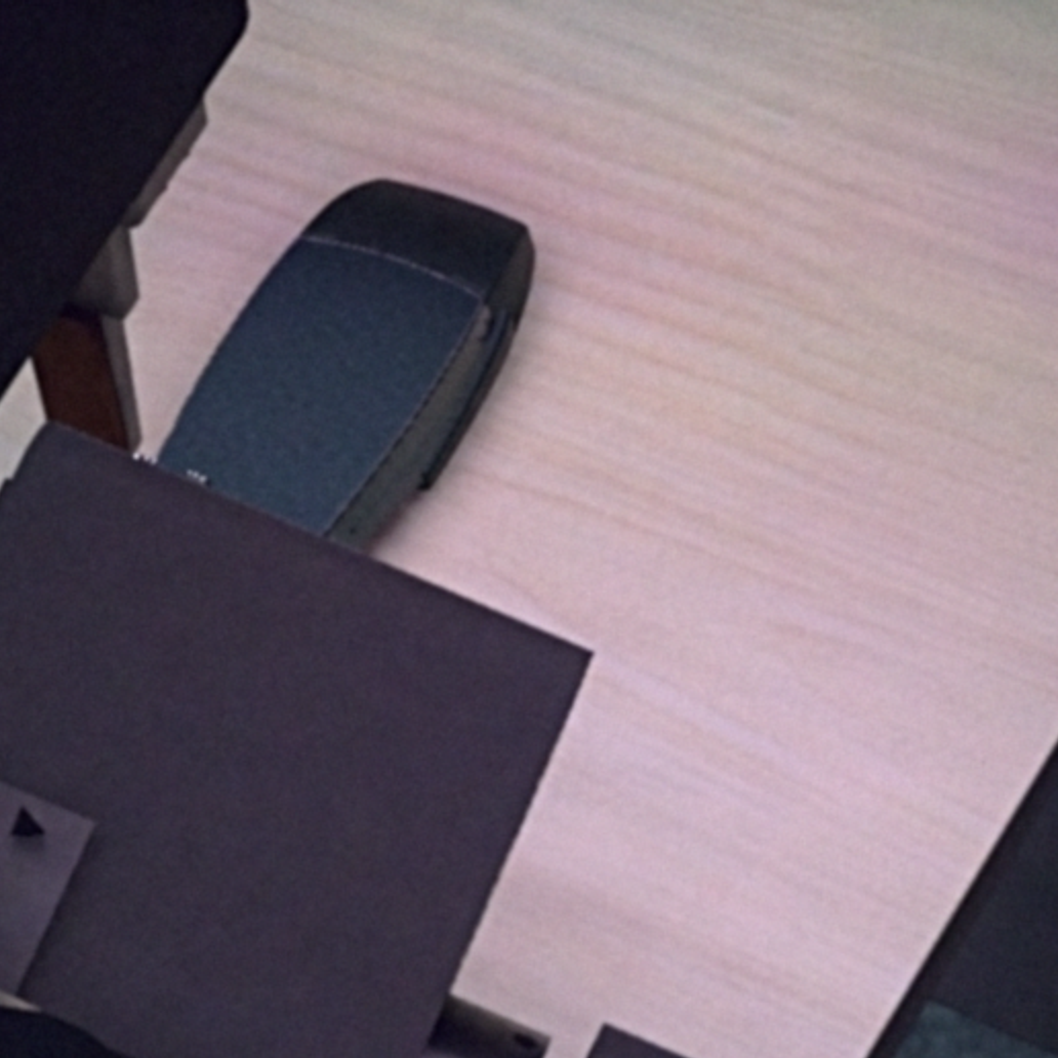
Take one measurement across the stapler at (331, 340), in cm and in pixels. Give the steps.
Actual size ≈ 5.1 cm
Endpoints: (256, 286), (465, 436)
Apparent size = √((465 − 256)² + (436 − 286)²) = 257 px
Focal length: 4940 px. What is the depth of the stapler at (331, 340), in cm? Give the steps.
Distance from the camera = focal length × actual size / apparent size = 4940 × 5.1 / 257 = 98.0 cm
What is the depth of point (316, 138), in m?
1.002
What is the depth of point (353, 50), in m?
1.016
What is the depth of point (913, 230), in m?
0.978
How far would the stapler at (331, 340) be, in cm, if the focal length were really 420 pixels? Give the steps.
Distance from the camera = focal length × actual size / apparent size = 420 × 5.1 / 257 = 8.3 cm
